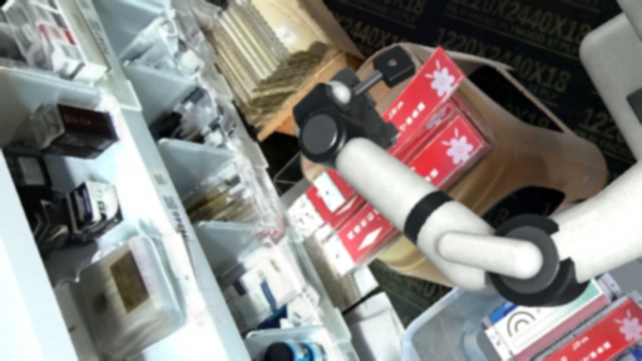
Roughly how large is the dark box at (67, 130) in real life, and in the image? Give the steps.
Physical size ≈ 12.9 cm
Opposite edges: (32, 126), (117, 137)
Size in the image = √((117 − 32)² + (137 − 126)²) = 86 px
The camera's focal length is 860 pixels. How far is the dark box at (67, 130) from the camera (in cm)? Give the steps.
Depth = focal length × physical size / size in the image = 860 × 12.9 / 86 = 129.0 cm
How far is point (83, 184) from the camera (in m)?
1.329
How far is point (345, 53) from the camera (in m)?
1.810
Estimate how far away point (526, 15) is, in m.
1.687
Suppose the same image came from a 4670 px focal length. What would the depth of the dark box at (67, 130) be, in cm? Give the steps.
Depth = focal length × physical size / size in the image = 4670 × 12.9 / 86 = 700.5 cm
